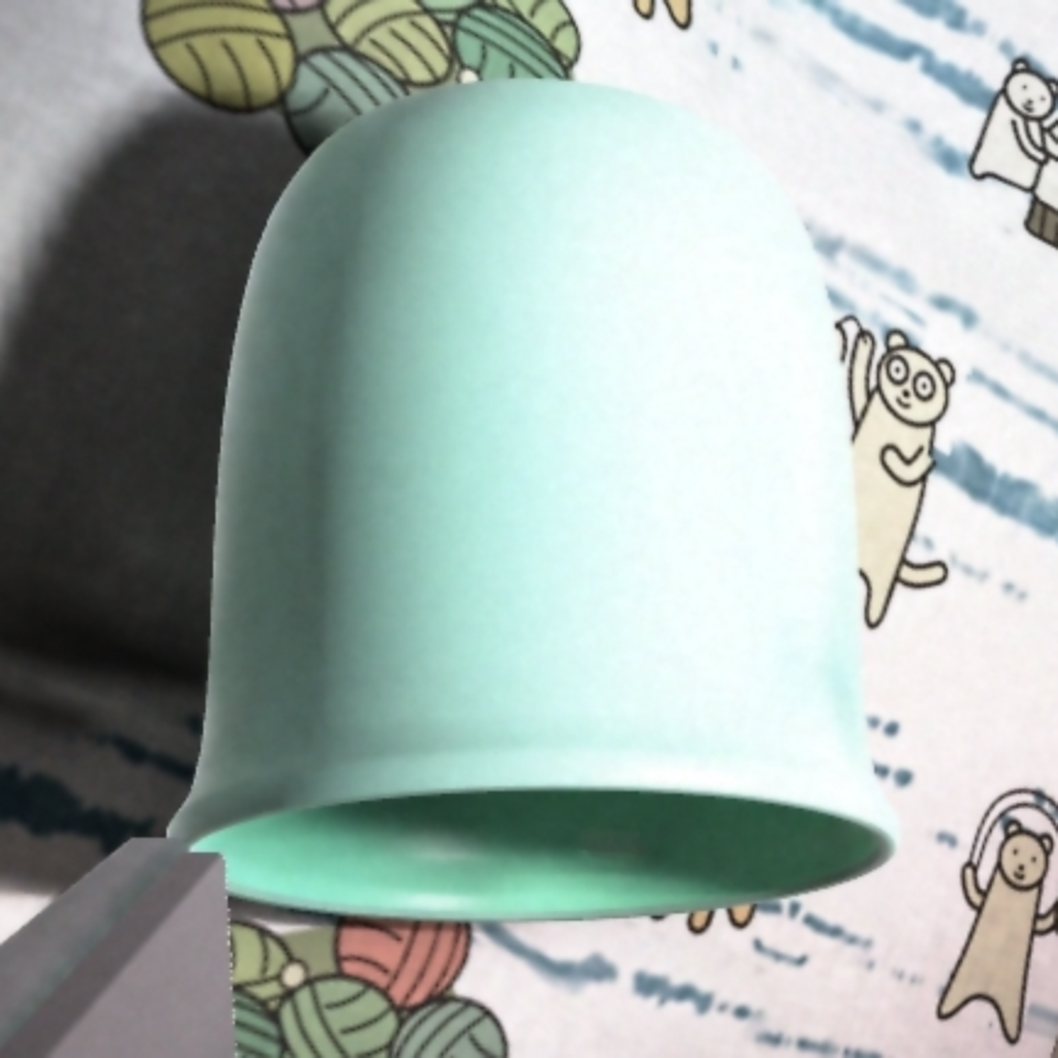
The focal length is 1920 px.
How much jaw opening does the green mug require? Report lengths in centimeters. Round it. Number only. 7
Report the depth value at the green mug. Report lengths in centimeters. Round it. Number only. 20
